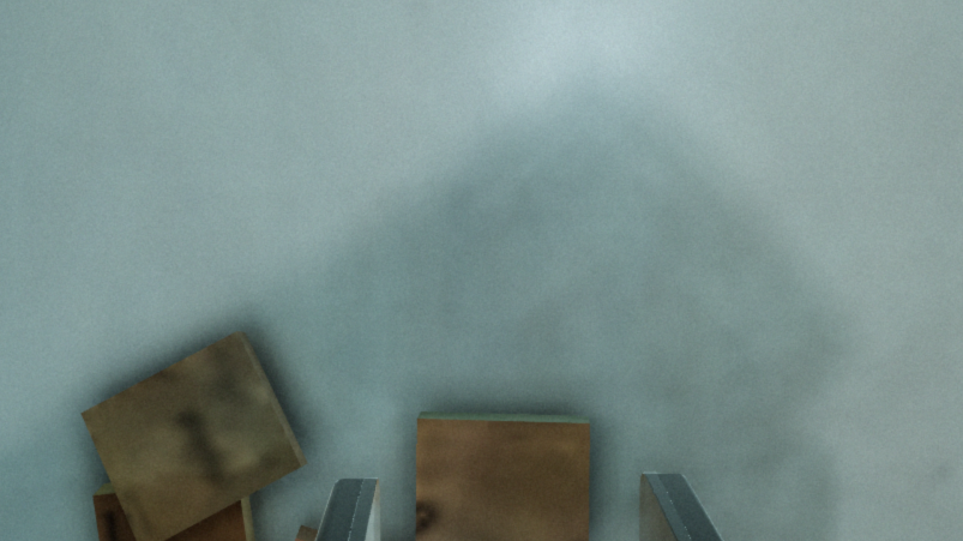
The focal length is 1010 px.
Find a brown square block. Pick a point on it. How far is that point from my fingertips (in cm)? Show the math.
Where the fingertips would meet: at (509, 540), depth ≈ 14.3 cm
Brown square block: at (470, 486), depth ≈ 16.3 cm
Ahead = object depth - fingertip depth = 16.3 - 14.3 = 2.0 cm
Right of the fingertips ≈ -0.5 cm
Down from the fingertips ≈ -0.1 cm
Distance = sqrt(ahead^2 + right^2 + down^2) = sqrt(2.0^2 + (-0.5)^2 + (-0.1)^2) = 2.1 cm
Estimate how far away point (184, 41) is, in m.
0.166
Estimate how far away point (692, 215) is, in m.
0.168
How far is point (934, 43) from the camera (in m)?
0.166
